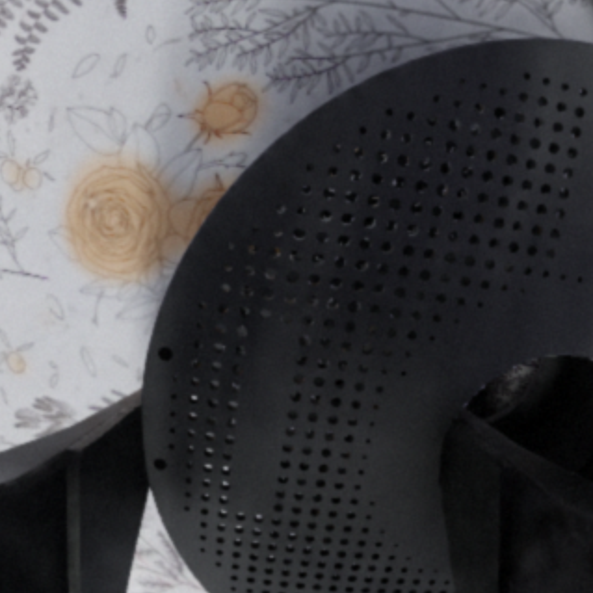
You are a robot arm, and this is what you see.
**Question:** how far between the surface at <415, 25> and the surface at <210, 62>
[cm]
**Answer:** About 7.0cm

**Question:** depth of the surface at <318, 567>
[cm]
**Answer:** About 14.2cm

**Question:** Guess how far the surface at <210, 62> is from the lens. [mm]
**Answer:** About 178mm

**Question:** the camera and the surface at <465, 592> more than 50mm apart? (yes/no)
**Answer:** Yes

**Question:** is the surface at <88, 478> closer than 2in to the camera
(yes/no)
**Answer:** No

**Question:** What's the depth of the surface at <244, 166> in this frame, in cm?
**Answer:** About 18.8cm

